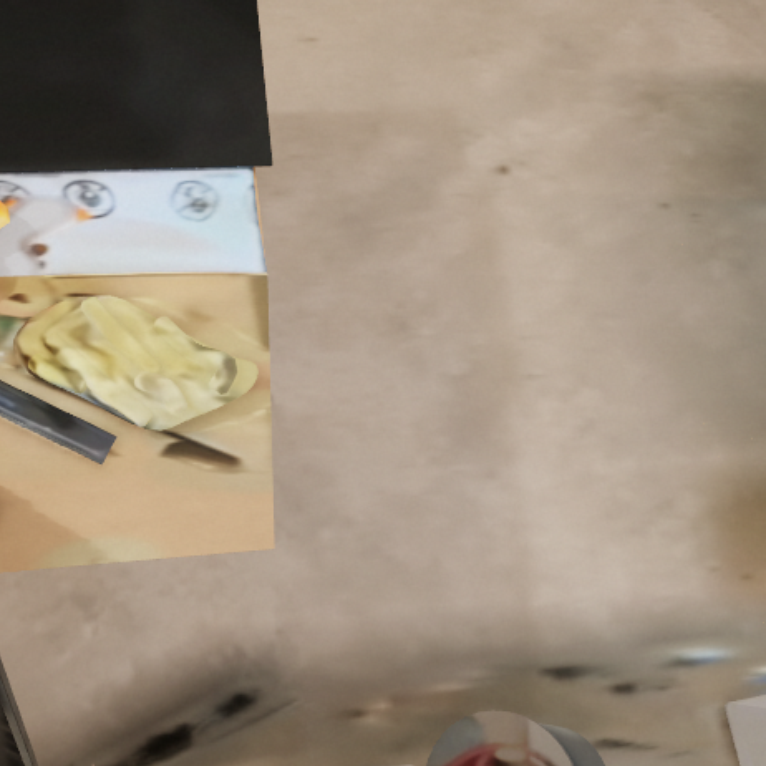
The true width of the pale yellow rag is 5.4in.
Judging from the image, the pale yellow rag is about 10.3in long.
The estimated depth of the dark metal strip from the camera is 41.5in.
